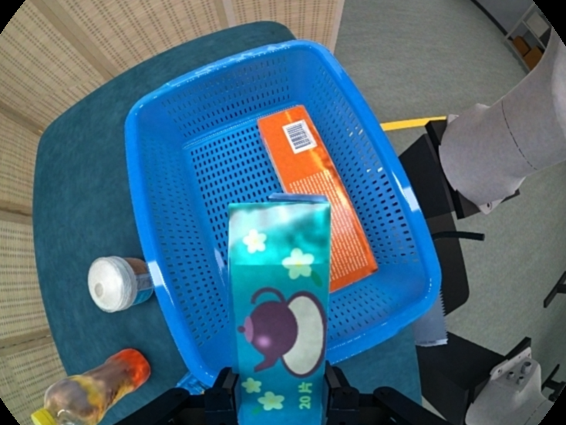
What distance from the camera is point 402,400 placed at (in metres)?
0.069

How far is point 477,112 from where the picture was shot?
228 millimetres

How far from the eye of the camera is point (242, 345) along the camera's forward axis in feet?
0.360

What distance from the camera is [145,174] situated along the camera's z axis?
21.7cm

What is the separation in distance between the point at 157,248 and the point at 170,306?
0.057m

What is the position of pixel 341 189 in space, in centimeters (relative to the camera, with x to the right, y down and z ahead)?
(6.6, -2.6, 25.5)

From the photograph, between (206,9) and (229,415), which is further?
(206,9)

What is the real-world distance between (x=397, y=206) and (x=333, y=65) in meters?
0.176

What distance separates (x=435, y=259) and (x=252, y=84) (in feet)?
0.979

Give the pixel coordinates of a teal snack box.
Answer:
[273,351]

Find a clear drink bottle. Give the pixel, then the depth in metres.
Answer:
(90,385), 0.145 metres

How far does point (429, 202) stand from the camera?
36.3 cm

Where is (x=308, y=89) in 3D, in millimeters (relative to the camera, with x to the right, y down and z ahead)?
(36, -173, 289)

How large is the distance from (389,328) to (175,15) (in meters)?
1.015

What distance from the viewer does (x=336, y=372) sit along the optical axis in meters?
0.113

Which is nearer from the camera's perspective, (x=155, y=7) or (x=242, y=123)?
(x=242, y=123)

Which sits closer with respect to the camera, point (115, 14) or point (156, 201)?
point (156, 201)

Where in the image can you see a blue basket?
[394, 278]

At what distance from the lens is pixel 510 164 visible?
184mm

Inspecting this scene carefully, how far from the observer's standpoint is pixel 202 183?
310 mm
